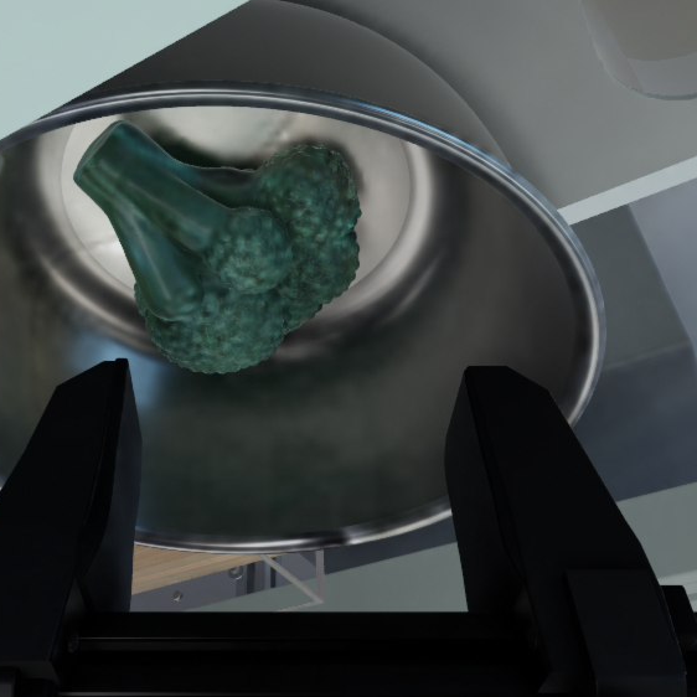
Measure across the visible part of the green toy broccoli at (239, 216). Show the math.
Real span ~ 4.3 cm
Opposite edges: (131, 269), (347, 164)
Span in the image = sqrt((347 - 131)**2 + (269 - 164)**2) = 240 px
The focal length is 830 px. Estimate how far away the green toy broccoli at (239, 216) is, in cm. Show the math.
Depth = focal length * real span / span in the image = 830 * 4.3 / 240 = 14.9 cm
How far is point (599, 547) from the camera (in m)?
0.102
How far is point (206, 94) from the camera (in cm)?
9.4
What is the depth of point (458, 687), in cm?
9.7
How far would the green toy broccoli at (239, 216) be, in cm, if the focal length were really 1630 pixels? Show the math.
Depth = focal length * real span / span in the image = 1630 * 4.3 / 240 = 29.2 cm
